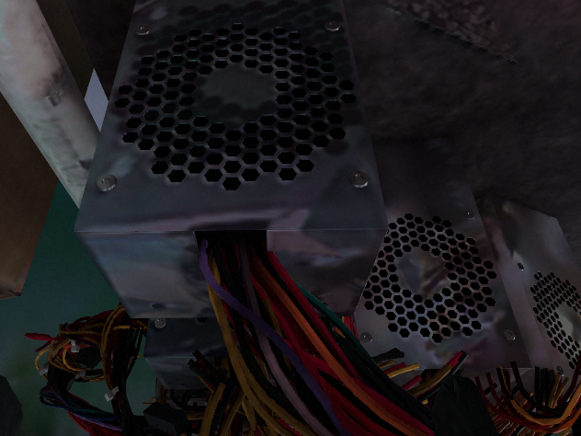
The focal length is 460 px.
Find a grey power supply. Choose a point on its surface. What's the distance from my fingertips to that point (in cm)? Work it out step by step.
Where the fingertips would meet: pixel (228, 333), depth ≈ 11.8 cm
Grey power supply: pixel (219, 129), depth ≈ 14.7 cm
Forward = object depth − fingertip depth = 14.7 − 11.8 = 2.9 cm
Right of the fingertips ≈ -0.5 cm
Down from the fingertips ≈ -5.5 cm
Total distance = √(forward² + right² + down²) = √(2.9² + (-0.5)² + (-5.5)²) = 6.2 cm
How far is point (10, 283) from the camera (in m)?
0.274
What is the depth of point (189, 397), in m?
0.262
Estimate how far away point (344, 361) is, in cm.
11.7
